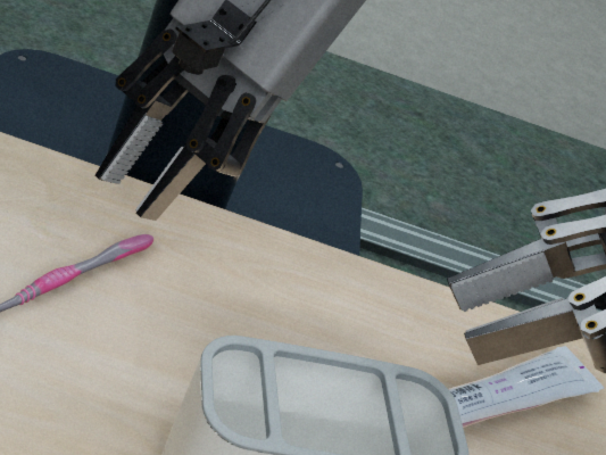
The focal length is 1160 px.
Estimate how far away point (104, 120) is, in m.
1.52
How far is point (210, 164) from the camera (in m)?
0.75
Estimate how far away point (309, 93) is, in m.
2.22
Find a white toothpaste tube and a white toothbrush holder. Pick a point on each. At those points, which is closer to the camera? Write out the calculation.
White toothpaste tube: pixel (529, 393), depth ≈ 82.9 cm
White toothbrush holder: pixel (243, 440), depth ≈ 60.3 cm
Depths: 60.3 < 82.9
Closer to the camera: white toothbrush holder
